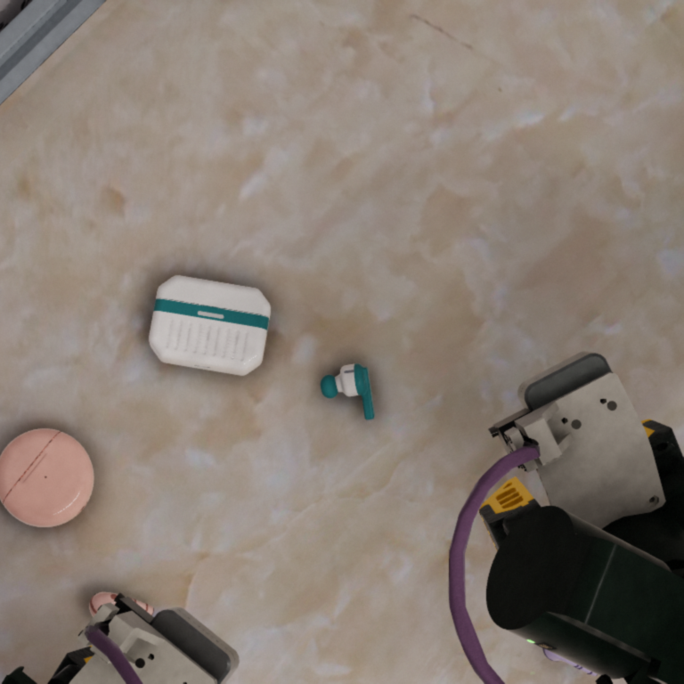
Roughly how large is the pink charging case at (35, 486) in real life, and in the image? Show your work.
True size: about 5.1 cm
Edge pixels: (9, 512), (79, 443)
Size in pixels = sqrt((79 - 9)^2 + (512 - 443)^2) = 98 px
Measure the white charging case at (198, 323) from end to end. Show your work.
True size: about 6.0 cm
Edge pixels: (153, 316), (266, 334)
Size in pixels = sqrt((266 - 153)^2 + (334 - 316)^2) = 114 px
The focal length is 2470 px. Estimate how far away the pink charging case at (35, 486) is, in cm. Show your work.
Depth = focal length * true size / size in pixels = 2470 * 5.1 / 98 = 128.5 cm
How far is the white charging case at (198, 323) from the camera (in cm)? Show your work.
Depth = focal length * true size / size in pixels = 2470 * 6.0 / 114 = 130.0 cm
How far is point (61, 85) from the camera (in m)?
1.341
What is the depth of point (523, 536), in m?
1.061
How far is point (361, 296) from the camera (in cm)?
131.6
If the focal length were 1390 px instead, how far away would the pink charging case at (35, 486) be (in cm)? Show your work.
Depth = focal length * true size / size in pixels = 1390 * 5.1 / 98 = 72.3 cm
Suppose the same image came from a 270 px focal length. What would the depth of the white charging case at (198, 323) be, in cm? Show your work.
Depth = focal length * true size / size in pixels = 270 * 6.0 / 114 = 14.2 cm
